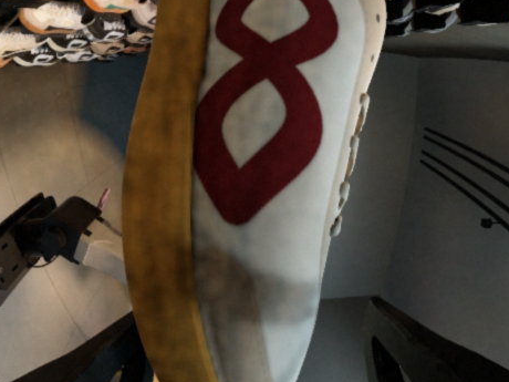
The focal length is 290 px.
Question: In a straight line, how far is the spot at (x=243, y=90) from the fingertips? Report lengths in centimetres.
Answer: The gap from the gripper tips to the spot at (x=243, y=90) is around 7.3 cm.

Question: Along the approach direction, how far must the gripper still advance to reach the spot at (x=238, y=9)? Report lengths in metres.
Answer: Along the tool axis, the spot at (x=238, y=9) sits beyond the tool tip by 0.028 m.

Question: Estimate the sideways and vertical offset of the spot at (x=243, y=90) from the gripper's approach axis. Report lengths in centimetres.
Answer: To center the spot at (x=243, y=90) on the tool axis, the gripper moves 0.4 cm to the left and 7.2 cm up.

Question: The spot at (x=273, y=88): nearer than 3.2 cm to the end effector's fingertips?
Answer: no

